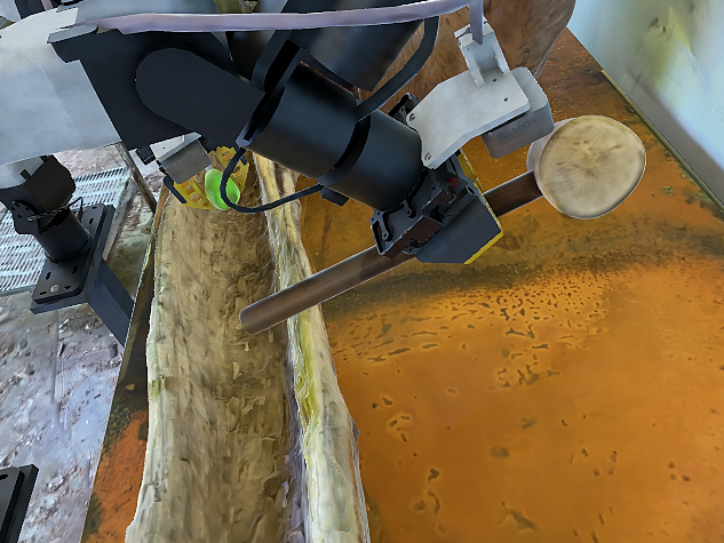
As for the spot at pixel (x=216, y=82) and the wooden mallet at (x=602, y=172), the farther away is the wooden mallet at (x=602, y=172).
In camera coordinates, the spot at pixel (x=291, y=148) has a depth of 12.8 inches.
Looking through the camera, the spot at pixel (x=477, y=46) is about 13.5 inches away.
From the camera's viewpoint, the farther of the spot at pixel (x=562, y=189) and the spot at pixel (x=402, y=2) is the spot at pixel (x=562, y=189).
